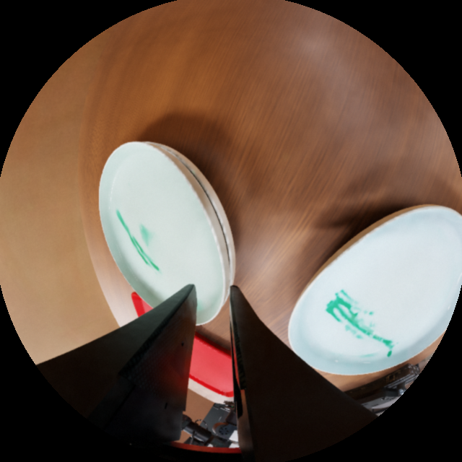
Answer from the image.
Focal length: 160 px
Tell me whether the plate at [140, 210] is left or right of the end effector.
Looks like left.
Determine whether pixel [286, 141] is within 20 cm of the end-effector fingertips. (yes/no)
yes
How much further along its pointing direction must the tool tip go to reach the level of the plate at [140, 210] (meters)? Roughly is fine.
0.08 m or so.
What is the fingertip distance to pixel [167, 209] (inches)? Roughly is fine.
3 in.
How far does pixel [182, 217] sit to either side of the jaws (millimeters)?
Close to 27 mm to the left.
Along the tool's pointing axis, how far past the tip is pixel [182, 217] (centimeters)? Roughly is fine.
Roughly 5 cm ahead of the tips.
